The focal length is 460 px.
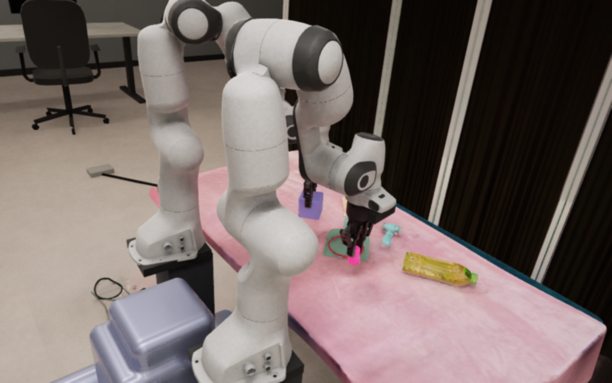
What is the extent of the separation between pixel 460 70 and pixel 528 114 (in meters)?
0.37

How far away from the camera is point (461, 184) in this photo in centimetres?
202.3

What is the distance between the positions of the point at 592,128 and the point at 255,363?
1.27m

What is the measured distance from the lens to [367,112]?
8.051 ft

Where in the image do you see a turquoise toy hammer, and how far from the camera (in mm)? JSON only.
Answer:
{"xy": [395, 230], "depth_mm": 1533}

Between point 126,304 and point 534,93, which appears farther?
point 534,93

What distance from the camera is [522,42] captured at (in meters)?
1.65

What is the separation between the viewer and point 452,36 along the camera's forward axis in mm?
1925

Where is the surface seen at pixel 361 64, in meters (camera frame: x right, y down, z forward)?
(0.280, -0.643, 2.306)

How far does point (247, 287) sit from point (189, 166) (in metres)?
0.41

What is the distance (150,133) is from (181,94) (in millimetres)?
168

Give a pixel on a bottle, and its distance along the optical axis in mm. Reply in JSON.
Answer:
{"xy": [419, 268], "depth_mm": 1328}

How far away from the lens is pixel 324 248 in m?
1.44

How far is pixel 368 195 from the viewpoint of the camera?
1134 millimetres

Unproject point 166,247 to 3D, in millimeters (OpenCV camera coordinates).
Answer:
(-400, 160, 1304)

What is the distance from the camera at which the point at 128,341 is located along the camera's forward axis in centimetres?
104.0

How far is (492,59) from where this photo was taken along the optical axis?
177.5 centimetres

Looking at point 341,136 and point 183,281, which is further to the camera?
point 341,136
